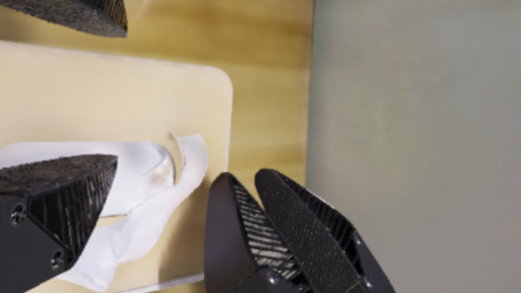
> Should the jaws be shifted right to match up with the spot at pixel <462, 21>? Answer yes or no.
yes
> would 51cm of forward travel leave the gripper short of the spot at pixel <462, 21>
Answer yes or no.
no
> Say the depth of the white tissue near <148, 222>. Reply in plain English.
I'd estimate 22.1cm.
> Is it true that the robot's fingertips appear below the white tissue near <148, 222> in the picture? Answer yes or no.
No.
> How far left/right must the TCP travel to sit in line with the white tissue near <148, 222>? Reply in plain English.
It comes to 0.4cm right.
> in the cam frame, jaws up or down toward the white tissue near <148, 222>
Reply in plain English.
Should be down.
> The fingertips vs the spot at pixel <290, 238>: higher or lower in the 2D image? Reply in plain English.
In the 2D image, the fingertips appear higher than the spot at pixel <290, 238>.
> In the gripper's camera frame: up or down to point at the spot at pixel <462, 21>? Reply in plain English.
Shift up, then it points at the spot at pixel <462, 21>.
